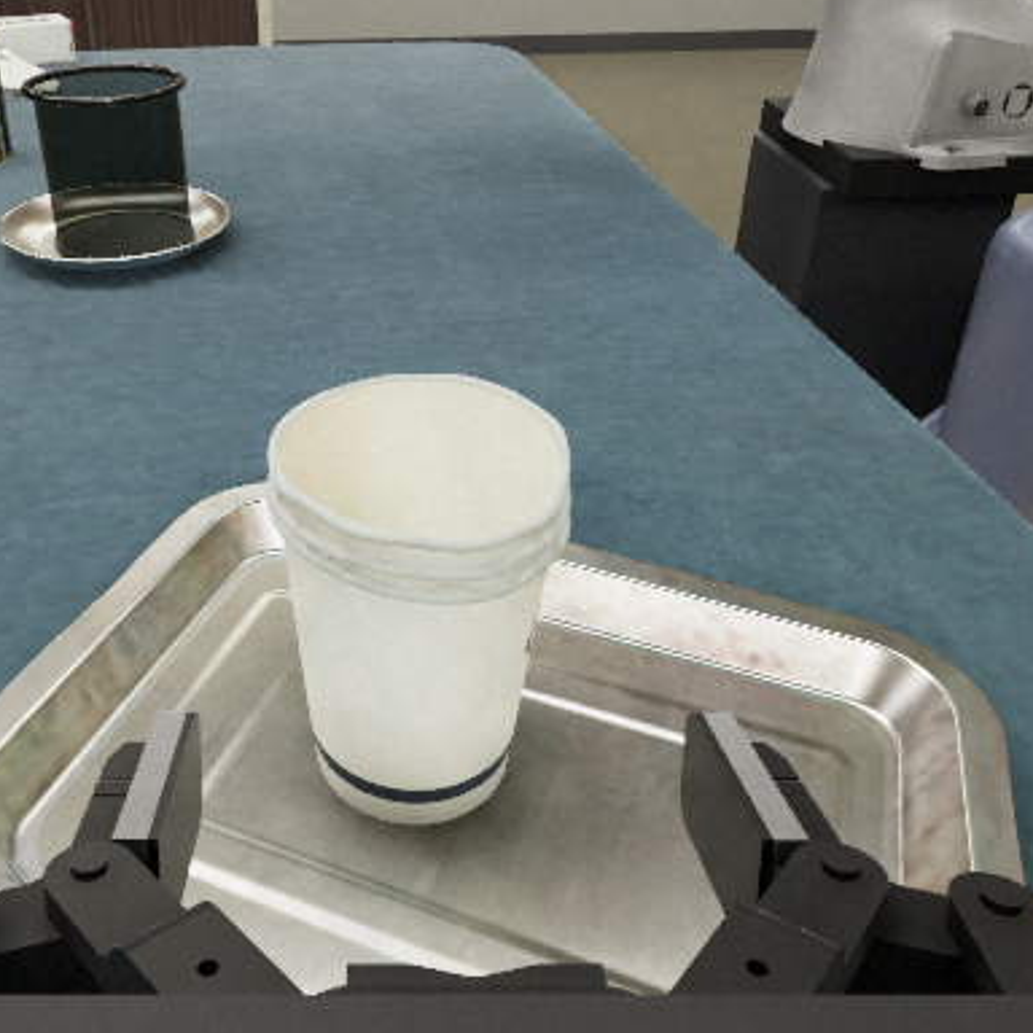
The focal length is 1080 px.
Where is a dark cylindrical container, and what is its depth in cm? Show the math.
Location: (111, 114)
Edge pixels: (43, 165), (185, 155)
Size in the image = √((185 - 43)² + (165 - 155)²) = 142 px
True size ≈ 8.0 cm
Depth = focal length · true size / size in the image = 1080 · 8.0 / 142 = 60.8 cm
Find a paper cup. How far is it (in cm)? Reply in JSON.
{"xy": [410, 501], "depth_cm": 30.4}
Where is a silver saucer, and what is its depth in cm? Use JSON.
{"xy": [20, 230], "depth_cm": 66.5}
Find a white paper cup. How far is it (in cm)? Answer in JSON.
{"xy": [439, 733], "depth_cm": 26.2}
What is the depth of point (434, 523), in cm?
30.6
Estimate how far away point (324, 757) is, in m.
0.289
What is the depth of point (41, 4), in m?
1.601
